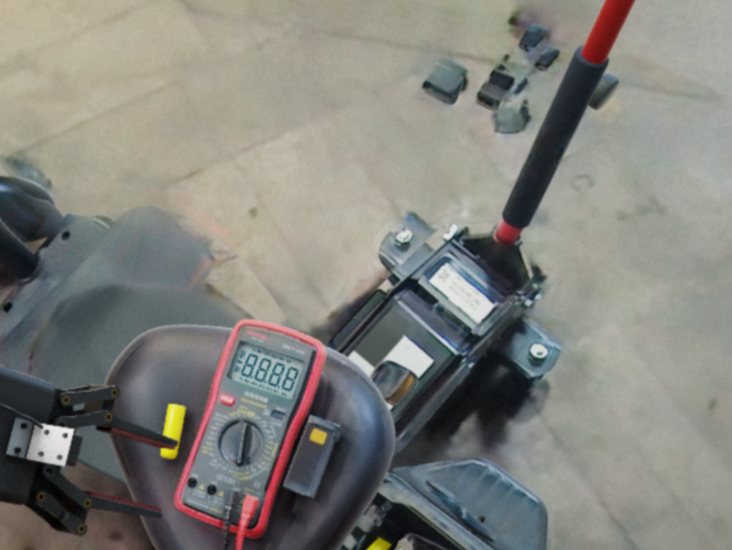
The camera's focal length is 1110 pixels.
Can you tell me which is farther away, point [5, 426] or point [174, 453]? point [174, 453]
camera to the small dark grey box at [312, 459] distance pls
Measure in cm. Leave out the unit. 99.2
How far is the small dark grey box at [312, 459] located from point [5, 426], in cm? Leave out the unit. 29.9
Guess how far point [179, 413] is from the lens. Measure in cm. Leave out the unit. 102.3
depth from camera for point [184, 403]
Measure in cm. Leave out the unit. 104.1
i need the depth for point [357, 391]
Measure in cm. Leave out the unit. 104.2
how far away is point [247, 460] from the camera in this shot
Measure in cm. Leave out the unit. 99.4
